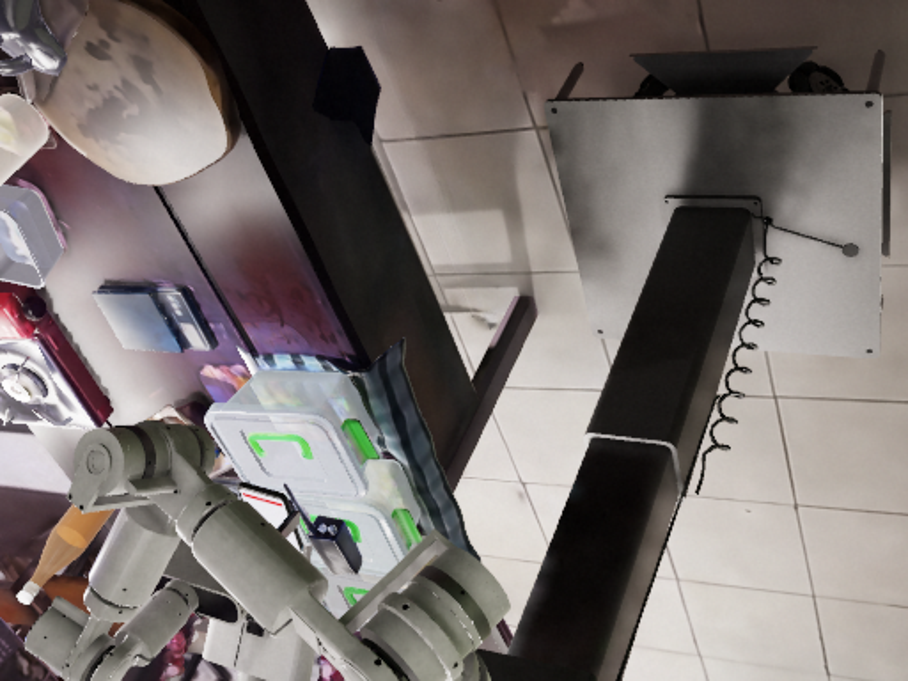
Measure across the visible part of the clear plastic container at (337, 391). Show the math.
Physical span ≈ 22.7 cm
Opposite edges: (249, 379), (377, 439)
Apparent span = √((377 - 249)² + (439 - 379)²) = 141 px
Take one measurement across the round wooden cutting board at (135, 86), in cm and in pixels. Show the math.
Physical span ≈ 24.2 cm
Opposite edges: (70, 43), (231, 150)
Apparent span = √((231 - 70)² + (150 - 43)²) = 193 px
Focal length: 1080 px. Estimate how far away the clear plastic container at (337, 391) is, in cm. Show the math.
Depth = focal length × physical span / apparent span = 1080 × 22.7 / 141 = 173.9 cm
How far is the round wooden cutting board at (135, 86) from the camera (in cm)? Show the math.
Depth = focal length × physical span / apparent span = 1080 × 24.2 / 193 = 135.4 cm
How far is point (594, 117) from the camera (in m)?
1.919
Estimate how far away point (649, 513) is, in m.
1.479
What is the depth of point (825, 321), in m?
2.035
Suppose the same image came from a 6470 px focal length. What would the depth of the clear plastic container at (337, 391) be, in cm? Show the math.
Depth = focal length × physical span / apparent span = 6470 × 22.7 / 141 = 1041.6 cm
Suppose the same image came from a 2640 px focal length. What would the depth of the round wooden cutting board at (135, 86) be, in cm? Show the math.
Depth = focal length × physical span / apparent span = 2640 × 24.2 / 193 = 331.0 cm
